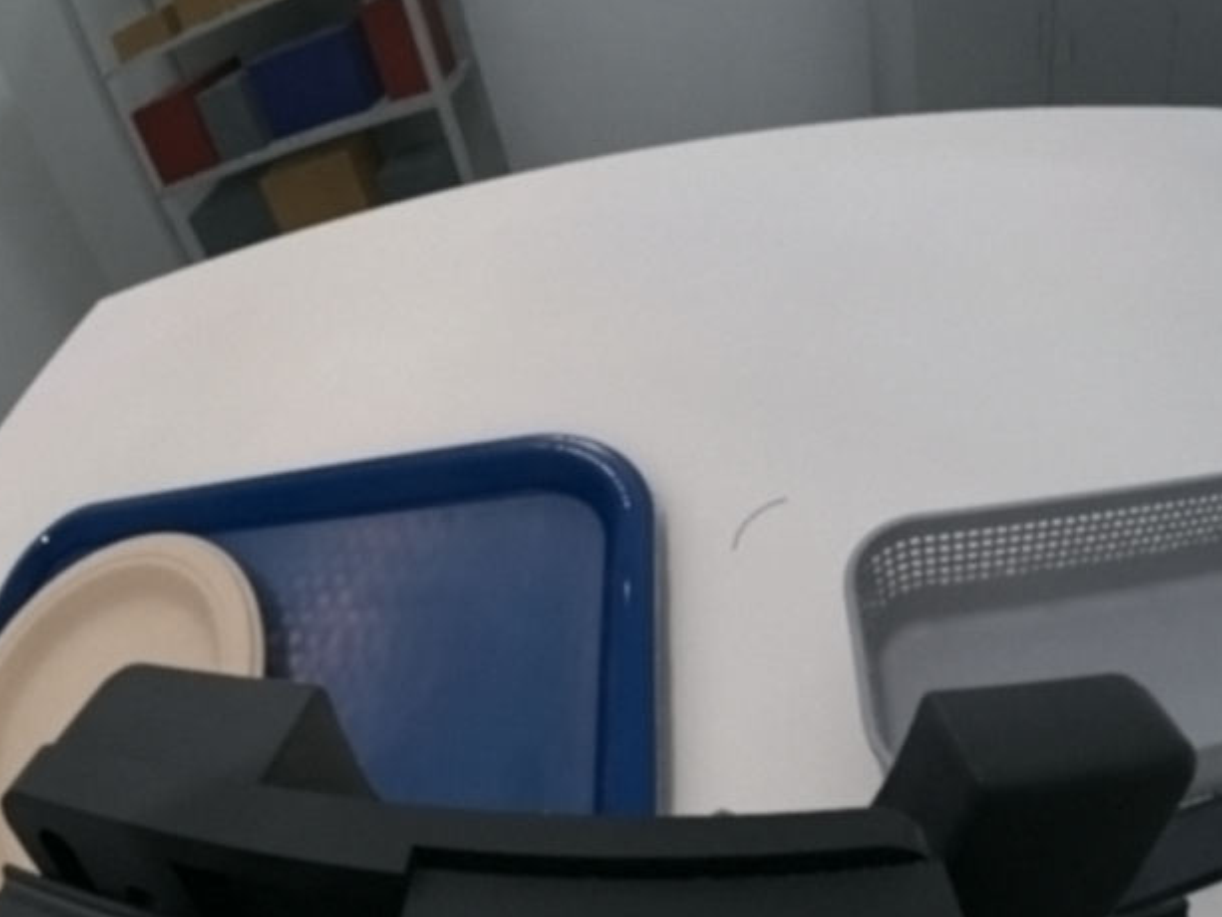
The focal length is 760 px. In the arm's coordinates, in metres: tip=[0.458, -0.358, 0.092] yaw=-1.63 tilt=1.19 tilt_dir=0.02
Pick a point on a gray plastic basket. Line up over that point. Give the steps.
Gray plastic basket: at (1197, 601)
Where the gripper would land: (688, 908)
Offset right in the image ≈ 0.204 m
Offset up in the image ≈ 0.078 m
Image right, in the arm's axes = (cos(yaw), sin(yaw)) = (cos(-1.63), sin(-1.63)) = (-0.059, -0.998)
Image up, in the arm's axes = (-sin(yaw), cos(yaw)) = (0.998, -0.059)
Move = offset right × image right + offset up × image up = 0.204 × (-0.059, -0.998) + 0.078 × (0.998, -0.059) = (0.066, -0.208) m
Goal = tip + move = (0.458, -0.358) + (0.066, -0.208) = (0.524, -0.566) m
Length of the move = √(0.066² + (-0.208)²) = 0.218 m
Lined up before moving (within 0.02 m)? 0.218 ≥ 0.02, so no
